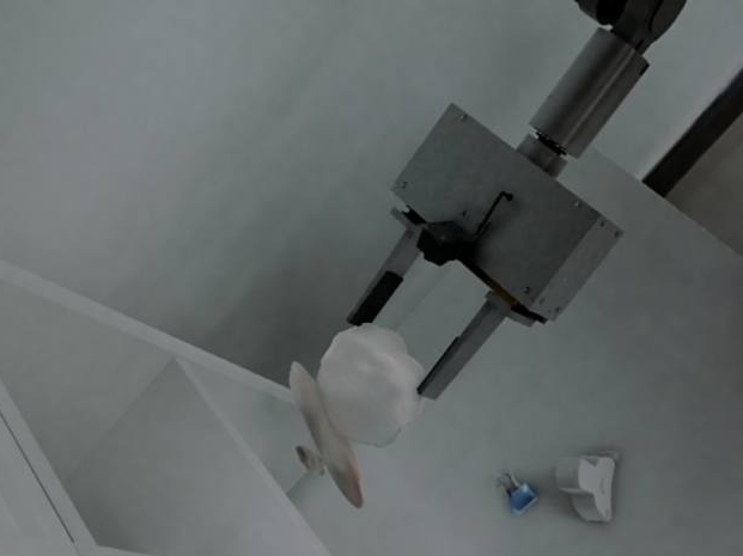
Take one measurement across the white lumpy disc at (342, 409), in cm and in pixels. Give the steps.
True span ≈ 12.9 cm
Opposite edges: (307, 469), (391, 330)
Span in pixels = sqrt((391 - 307)^2 + (469 - 330)^2) = 162 px
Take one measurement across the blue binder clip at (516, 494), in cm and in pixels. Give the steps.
True span ≈ 4.0 cm
Opposite edges: (498, 472), (527, 507)
Span in pixels = sqrt((527 - 498)^2 + (507 - 472)^2) = 45 px
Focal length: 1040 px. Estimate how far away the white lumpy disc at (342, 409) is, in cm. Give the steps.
Distance from the camera = focal length * true span / span in pixels = 1040 * 12.9 / 162 = 82.8 cm
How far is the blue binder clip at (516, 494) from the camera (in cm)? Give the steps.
Distance from the camera = focal length * true span / span in pixels = 1040 * 4.0 / 45 = 92.4 cm
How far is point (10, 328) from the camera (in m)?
0.706
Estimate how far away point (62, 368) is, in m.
0.758
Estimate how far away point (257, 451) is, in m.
0.969
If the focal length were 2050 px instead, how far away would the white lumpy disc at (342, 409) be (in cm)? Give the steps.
Distance from the camera = focal length * true span / span in pixels = 2050 * 12.9 / 162 = 163.2 cm
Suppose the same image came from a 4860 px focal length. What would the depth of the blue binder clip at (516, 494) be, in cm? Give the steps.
Distance from the camera = focal length * true span / span in pixels = 4860 * 4.0 / 45 = 432.0 cm
